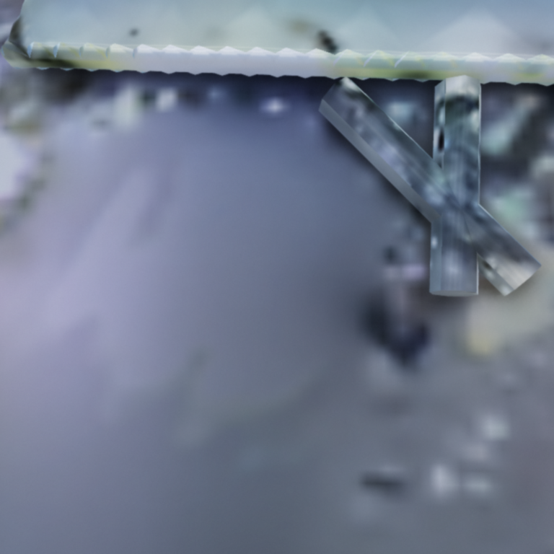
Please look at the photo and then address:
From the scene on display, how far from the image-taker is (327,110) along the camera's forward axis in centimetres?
14.5

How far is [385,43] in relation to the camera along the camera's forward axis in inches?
5.47

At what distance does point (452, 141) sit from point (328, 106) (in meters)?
0.033

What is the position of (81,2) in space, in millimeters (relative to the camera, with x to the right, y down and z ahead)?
(-55, -77, 154)

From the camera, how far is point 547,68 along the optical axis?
0.134 m

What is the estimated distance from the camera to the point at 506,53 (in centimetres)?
13.4

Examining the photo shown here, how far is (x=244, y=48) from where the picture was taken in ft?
0.471

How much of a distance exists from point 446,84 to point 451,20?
1.6cm

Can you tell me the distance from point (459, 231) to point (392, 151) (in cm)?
2.6

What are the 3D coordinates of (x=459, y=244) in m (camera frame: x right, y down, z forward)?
(0.044, -0.008, 0.132)

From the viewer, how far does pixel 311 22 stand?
143 mm

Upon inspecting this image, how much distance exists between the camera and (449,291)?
5.23 inches

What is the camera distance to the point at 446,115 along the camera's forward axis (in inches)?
5.45
